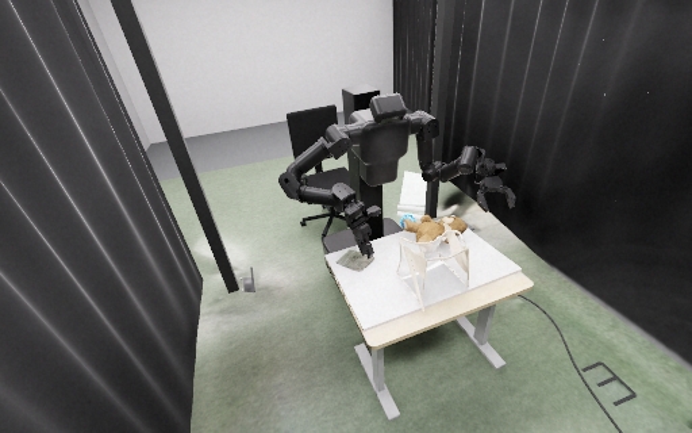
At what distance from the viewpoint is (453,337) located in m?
1.939

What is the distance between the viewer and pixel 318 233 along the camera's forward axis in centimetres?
293.1

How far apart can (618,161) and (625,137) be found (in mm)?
120

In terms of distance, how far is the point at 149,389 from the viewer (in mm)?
1151

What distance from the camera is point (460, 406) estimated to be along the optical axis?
5.297 ft

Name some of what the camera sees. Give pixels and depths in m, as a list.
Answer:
- clear tote bag (425, 260): 1.308 m
- grey textured cloth (354, 257): 1.661 m

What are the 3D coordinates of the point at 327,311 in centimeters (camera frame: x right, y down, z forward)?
(-12.3, 64.2, 217.8)

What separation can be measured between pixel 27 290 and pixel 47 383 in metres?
0.221

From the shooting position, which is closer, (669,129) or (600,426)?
(669,129)

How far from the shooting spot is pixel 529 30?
6.240 ft

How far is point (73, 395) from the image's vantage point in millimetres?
803

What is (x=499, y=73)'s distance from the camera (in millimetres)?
2190

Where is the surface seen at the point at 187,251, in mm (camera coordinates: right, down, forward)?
(-984, 214, 2003)

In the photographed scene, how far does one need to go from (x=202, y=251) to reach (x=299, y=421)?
1.769 m

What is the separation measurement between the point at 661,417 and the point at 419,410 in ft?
3.630

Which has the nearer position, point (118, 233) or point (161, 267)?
point (118, 233)

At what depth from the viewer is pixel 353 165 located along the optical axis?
1885 mm

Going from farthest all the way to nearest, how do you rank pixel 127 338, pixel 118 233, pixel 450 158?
1. pixel 450 158
2. pixel 118 233
3. pixel 127 338
